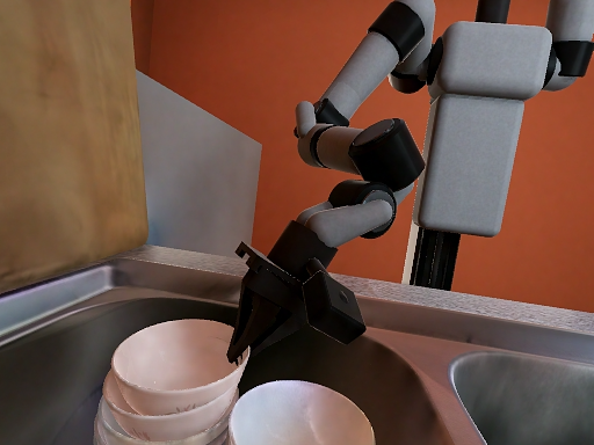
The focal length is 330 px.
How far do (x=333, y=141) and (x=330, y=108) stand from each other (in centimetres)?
17.5

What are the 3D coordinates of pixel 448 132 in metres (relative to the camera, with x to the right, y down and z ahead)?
(0.308, -0.183, 0.682)

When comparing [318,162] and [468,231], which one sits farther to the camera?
[468,231]

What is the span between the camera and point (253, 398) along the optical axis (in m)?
0.311

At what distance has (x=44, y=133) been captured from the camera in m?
0.329

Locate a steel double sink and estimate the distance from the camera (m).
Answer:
[430,359], 0.313 m

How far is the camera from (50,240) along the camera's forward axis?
33.1cm

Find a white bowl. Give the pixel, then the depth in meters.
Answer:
(169, 372), 0.337 meters

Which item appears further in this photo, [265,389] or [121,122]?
[121,122]

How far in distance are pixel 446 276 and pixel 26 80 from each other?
84.3 cm

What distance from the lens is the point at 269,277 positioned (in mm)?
289

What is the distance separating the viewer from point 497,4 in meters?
0.662

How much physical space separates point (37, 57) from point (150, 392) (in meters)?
0.328

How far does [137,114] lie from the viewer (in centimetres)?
49.8

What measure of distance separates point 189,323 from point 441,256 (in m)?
0.671

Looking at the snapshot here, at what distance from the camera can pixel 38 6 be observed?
1.076 feet

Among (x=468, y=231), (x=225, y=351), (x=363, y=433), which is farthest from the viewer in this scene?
(x=468, y=231)

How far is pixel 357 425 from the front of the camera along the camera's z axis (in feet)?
0.974

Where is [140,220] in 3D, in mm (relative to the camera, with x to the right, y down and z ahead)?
(-231, -3, 497)
